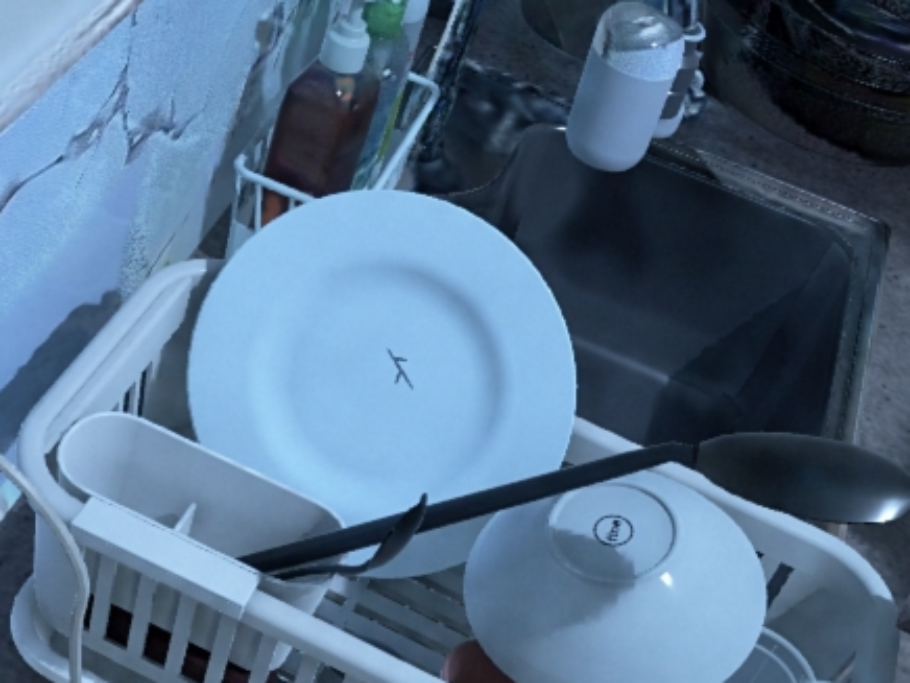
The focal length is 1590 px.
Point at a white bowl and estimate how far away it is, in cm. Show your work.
Pixel: (668, 569)
Opposite edges: (478, 639), (759, 560)
Apparent size = √((759 − 478)² + (639 − 560)²) = 292 px
True size ≈ 14.5 cm
Distance = focal length × true size / apparent size = 1590 × 14.5 / 292 = 79.0 cm
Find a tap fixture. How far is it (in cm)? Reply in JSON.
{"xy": [639, 49], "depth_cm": 106.3}
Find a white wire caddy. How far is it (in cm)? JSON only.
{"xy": [241, 222], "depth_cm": 116.6}
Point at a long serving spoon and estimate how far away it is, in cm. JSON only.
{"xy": [869, 483], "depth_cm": 63.6}
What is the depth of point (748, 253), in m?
1.433
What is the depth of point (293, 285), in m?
0.877
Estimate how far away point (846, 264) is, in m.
1.371
